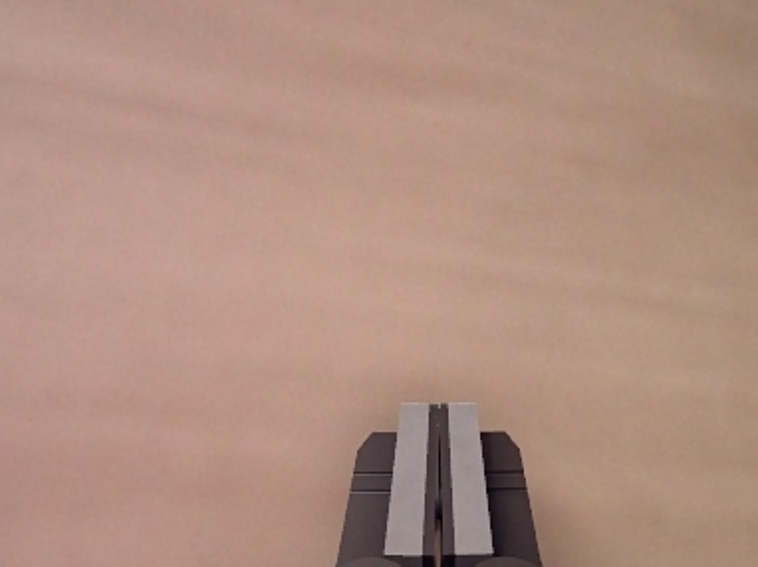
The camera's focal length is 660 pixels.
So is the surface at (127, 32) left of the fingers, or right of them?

Pretty sure it's left.

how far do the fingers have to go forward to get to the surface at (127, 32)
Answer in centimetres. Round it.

8 cm ahead.

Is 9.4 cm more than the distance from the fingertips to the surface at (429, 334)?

Yes

